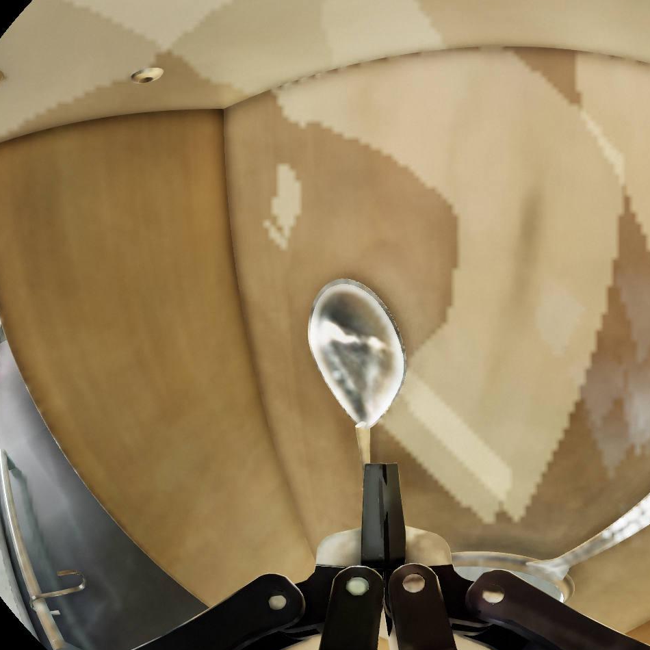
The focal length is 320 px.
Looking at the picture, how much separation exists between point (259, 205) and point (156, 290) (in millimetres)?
43

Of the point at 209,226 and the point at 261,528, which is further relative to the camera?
the point at 261,528

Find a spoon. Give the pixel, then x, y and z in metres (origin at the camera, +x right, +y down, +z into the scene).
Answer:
(362, 376), at (0.011, 0.016, 0.096)

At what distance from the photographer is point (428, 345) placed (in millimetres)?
80

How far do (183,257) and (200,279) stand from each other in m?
0.01

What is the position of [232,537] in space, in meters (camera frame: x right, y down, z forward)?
(-0.051, 0.107, 0.133)

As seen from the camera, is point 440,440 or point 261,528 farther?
point 261,528

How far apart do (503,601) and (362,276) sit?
0.294 feet

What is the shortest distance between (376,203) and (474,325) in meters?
0.04

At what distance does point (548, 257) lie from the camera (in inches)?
2.13

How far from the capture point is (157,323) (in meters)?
0.09

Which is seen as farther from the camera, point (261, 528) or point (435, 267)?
point (261, 528)

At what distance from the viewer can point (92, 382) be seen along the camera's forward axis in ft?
0.25

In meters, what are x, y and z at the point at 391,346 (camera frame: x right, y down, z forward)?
(0.017, 0.006, 0.082)

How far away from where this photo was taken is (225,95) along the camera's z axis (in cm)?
7.6

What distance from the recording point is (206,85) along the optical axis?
0.206 ft

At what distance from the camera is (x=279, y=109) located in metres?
0.08

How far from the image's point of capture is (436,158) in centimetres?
6.1
